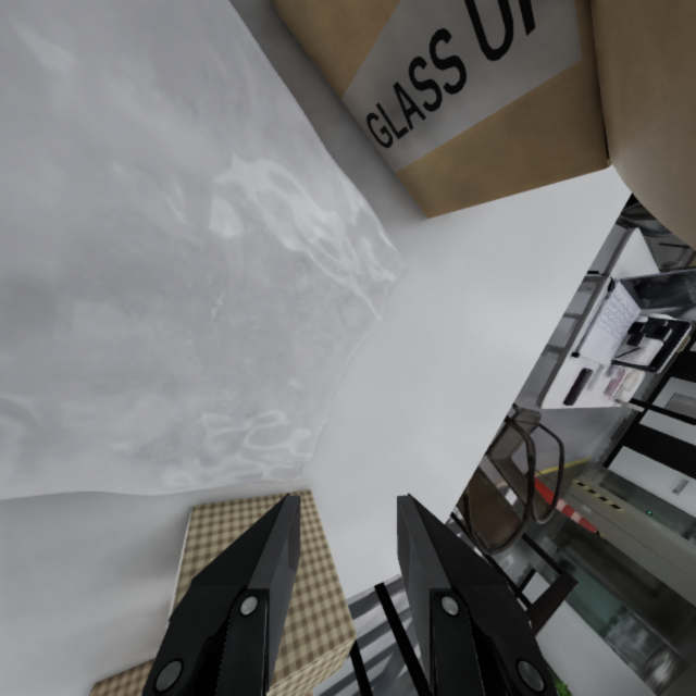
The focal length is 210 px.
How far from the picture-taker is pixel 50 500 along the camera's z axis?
0.124 metres

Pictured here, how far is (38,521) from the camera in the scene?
12.4 centimetres

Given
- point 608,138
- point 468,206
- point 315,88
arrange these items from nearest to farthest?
1. point 608,138
2. point 315,88
3. point 468,206

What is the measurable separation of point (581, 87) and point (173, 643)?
0.195 metres

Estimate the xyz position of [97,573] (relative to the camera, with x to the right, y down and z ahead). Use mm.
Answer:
(-180, 162, 149)

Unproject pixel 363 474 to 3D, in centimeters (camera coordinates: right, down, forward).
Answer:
(1.9, 15.0, 24.7)

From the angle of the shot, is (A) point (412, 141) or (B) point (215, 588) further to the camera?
(A) point (412, 141)

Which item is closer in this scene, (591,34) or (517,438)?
(591,34)

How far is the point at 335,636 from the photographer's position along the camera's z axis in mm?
125

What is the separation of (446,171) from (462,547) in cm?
18.1

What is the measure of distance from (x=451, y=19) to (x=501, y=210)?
175 mm

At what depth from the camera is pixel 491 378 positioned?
30.3cm

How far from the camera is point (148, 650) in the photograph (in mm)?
193

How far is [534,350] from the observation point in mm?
334

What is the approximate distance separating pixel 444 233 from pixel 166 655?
24.9 cm

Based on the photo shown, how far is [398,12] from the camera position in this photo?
7.8cm

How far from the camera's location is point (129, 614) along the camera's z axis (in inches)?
6.77
